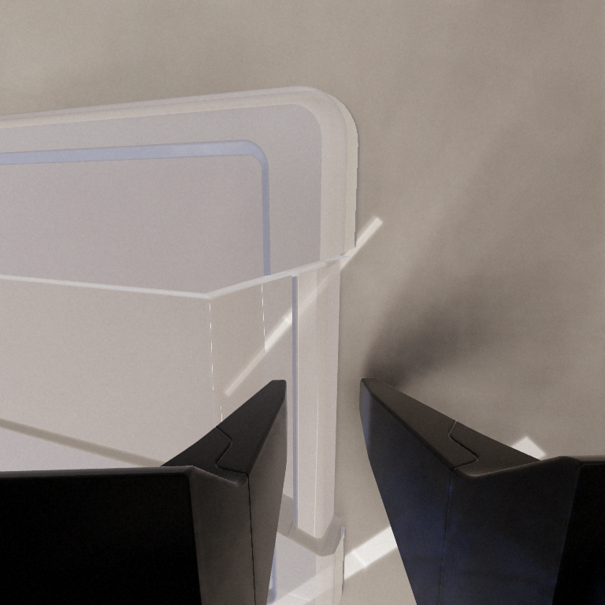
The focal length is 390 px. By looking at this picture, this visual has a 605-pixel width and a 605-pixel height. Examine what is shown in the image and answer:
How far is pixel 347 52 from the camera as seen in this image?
9.3 centimetres

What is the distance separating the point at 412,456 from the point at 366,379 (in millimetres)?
35

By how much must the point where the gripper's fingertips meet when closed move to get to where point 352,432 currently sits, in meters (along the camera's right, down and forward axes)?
(0.009, 0.012, 0.008)

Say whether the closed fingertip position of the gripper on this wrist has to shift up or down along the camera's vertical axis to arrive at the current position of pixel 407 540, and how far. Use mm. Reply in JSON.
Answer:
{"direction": "down", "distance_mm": 19}

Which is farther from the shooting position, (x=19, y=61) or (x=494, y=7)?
(x=19, y=61)

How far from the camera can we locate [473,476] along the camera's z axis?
5.3cm

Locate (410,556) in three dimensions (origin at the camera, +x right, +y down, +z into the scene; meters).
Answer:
(0.021, 0.048, 0.075)

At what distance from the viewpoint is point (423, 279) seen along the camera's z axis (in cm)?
10.0

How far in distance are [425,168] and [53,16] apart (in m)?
0.120

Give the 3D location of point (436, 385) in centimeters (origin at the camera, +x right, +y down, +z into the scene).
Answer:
(3.6, 2.2, 10.5)

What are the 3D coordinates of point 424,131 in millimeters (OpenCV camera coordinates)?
(28, -40, 92)

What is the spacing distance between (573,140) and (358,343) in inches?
2.66

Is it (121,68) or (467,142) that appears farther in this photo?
(121,68)

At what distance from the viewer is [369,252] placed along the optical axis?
4.05 inches

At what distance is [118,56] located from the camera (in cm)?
11.4

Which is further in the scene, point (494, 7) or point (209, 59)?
point (209, 59)

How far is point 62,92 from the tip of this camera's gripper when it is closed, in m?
0.124

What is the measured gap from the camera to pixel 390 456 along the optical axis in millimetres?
83

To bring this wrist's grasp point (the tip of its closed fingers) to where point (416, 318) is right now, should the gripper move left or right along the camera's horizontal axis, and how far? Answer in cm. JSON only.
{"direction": "right", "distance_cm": 2.4}

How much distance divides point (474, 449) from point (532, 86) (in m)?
0.075

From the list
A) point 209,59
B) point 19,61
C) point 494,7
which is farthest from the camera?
point 19,61

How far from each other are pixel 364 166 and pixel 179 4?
66mm

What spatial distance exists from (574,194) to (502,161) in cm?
1.7

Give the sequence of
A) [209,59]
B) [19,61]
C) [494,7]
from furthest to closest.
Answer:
[19,61], [209,59], [494,7]

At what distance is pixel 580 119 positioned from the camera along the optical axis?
8.1 centimetres

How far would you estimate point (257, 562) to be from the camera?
6.4 centimetres

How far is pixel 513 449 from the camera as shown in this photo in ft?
0.207
